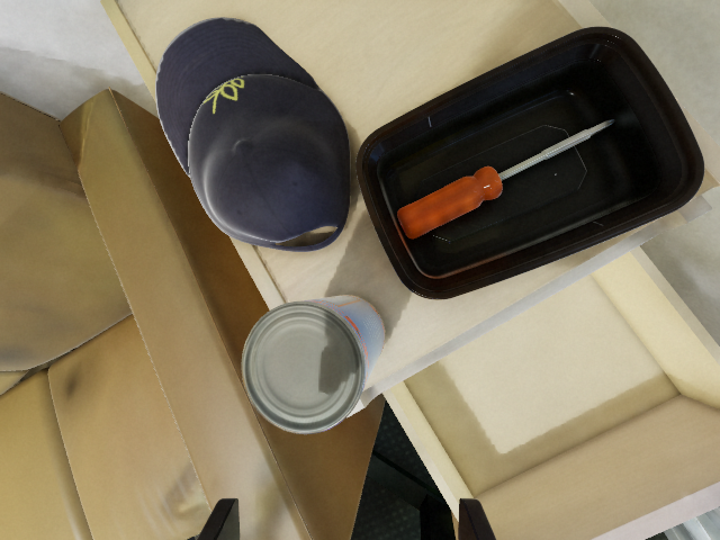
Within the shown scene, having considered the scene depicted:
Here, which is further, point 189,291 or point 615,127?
point 189,291

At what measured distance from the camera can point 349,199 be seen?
27.2 cm

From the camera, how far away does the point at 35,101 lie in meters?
0.41

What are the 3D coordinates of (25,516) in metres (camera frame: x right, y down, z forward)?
(-0.778, 0.574, 0.664)

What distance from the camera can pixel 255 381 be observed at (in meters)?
0.17

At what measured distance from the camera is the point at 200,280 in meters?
0.36

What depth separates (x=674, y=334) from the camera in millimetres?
326

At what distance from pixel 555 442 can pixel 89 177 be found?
0.74 metres

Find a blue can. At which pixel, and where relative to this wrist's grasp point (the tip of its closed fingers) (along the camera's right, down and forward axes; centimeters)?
[312, 354], offset (-2.3, -4.9, 3.9)

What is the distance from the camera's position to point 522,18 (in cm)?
26.2

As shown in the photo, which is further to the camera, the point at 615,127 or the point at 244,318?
the point at 244,318

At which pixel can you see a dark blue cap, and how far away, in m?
[282, 153], 0.217 m

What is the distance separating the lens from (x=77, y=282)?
50.7 centimetres

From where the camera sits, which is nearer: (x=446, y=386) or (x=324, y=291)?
(x=324, y=291)

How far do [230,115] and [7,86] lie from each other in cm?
37.8

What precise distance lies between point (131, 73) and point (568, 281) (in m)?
0.65

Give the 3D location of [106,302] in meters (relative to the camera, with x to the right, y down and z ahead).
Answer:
(-0.515, 0.065, 0.580)

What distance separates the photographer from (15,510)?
66.9cm

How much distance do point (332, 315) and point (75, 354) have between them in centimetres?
88.2
